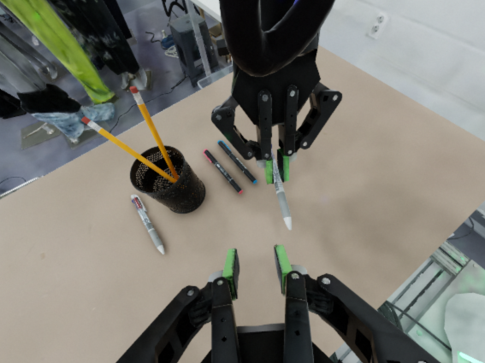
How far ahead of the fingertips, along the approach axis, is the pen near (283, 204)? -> 62 millimetres
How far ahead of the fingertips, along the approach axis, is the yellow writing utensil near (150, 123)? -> 99 millimetres
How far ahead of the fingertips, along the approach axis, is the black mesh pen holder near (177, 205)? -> 127 millimetres
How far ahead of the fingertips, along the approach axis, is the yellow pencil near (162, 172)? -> 131 millimetres
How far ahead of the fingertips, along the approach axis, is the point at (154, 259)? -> 110 millimetres
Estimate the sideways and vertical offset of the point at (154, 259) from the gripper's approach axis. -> 176 millimetres left; 87 millimetres down
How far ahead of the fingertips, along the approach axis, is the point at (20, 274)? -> 105 millimetres
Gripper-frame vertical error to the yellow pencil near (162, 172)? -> 63 millimetres up
